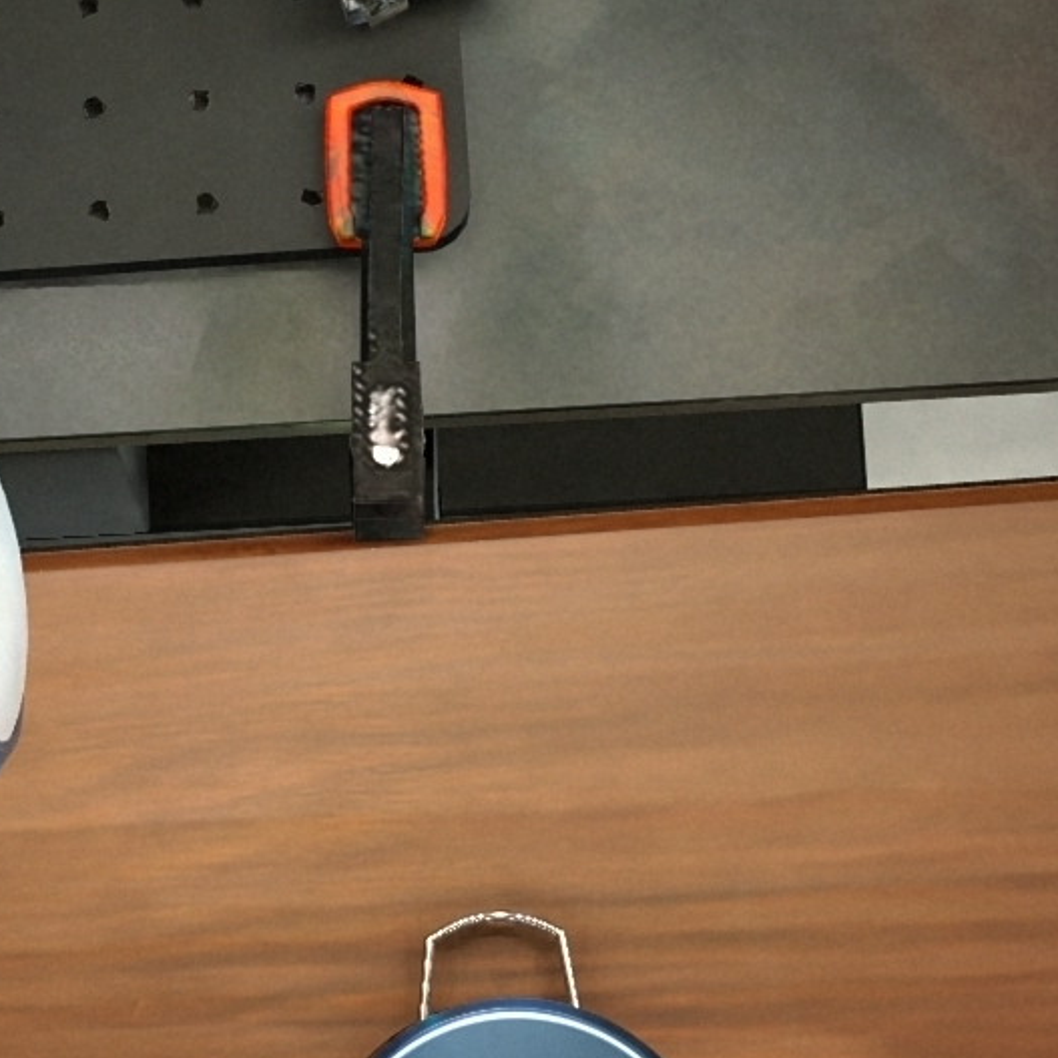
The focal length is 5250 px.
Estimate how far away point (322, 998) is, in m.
1.214
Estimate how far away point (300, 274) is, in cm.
126.2
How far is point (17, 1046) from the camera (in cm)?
121.5
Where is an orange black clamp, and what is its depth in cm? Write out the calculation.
Position in the image: (376, 137)
Edge pixels: (385, 82), (385, 542)
Apparent size = 542 − 82 = 460 px
True size ≈ 11.0 cm
Depth = focal length × true size / apparent size = 5250 × 11.0 / 460 = 125.5 cm
